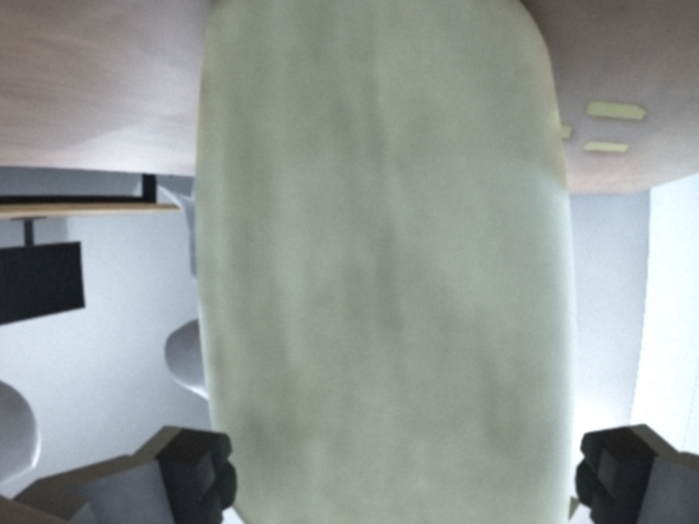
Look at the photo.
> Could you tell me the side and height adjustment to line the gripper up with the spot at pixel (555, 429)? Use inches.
right: 1.5; up: 0.0
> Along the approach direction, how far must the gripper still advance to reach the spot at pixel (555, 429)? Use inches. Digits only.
0.5
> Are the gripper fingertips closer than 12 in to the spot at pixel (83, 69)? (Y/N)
Y.
